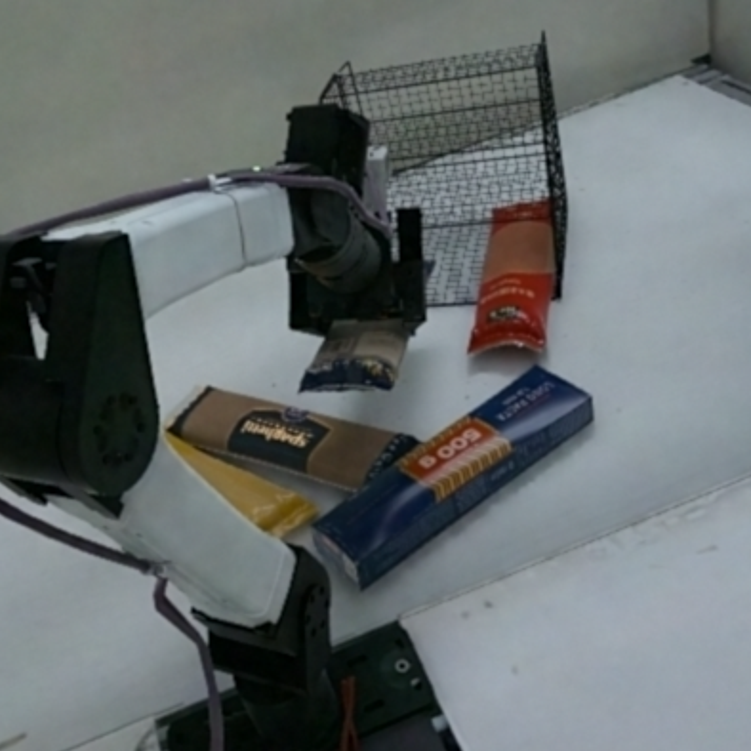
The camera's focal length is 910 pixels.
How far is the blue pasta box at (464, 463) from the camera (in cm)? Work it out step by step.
Real span ≈ 27.9 cm
Endpoints: (331, 562), (573, 383)
Span in pixels = sqrt((573 - 331)^2 + (562 - 383)^2) = 301 px
Depth = focal length * real span / span in pixels = 910 * 27.9 / 301 = 84.3 cm
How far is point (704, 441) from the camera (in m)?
0.794
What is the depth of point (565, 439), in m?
0.835
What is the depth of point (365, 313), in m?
0.775
